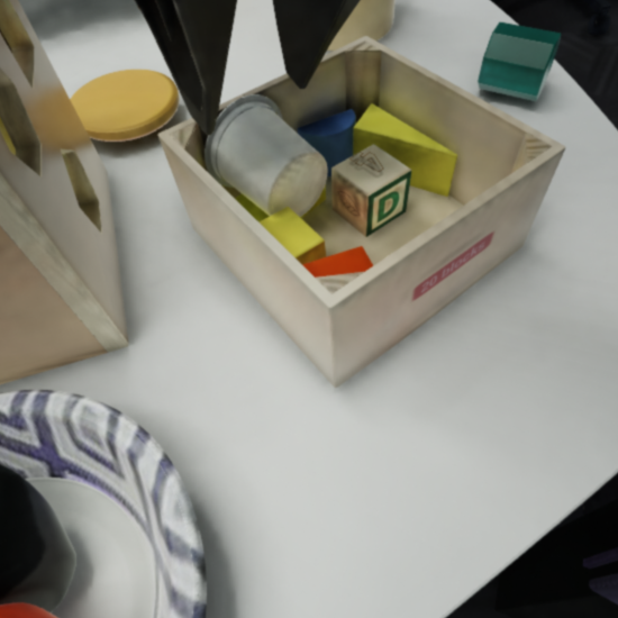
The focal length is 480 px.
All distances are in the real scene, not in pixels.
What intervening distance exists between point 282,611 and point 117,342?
13.8 cm

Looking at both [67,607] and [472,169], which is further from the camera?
[472,169]

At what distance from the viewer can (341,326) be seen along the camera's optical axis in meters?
0.178

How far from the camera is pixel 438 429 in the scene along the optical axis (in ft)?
0.657

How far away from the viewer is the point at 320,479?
19.2cm

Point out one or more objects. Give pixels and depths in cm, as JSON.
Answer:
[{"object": "letter block", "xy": [367, 180], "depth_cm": 24.3}, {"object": "white tapered cylinder", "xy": [245, 156], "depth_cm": 22.8}, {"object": "green block", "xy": [521, 74], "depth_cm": 30.8}, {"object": "orange round block", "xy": [98, 107], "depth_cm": 32.4}]

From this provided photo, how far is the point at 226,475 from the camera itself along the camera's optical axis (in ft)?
0.641

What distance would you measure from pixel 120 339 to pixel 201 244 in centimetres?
7.3

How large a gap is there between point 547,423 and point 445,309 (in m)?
0.069

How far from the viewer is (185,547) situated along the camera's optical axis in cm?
14.5

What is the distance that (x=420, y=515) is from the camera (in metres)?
0.181

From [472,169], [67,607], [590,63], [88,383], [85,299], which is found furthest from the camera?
[590,63]

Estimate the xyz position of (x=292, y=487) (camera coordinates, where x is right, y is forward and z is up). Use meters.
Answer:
(-0.007, 0.191, -0.072)

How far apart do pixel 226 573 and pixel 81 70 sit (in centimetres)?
38.9

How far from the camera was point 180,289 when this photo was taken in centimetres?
25.3

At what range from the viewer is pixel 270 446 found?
201mm

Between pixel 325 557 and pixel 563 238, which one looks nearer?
pixel 325 557

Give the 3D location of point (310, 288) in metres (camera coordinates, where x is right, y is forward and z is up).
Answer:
(0.001, 0.170, 0.007)
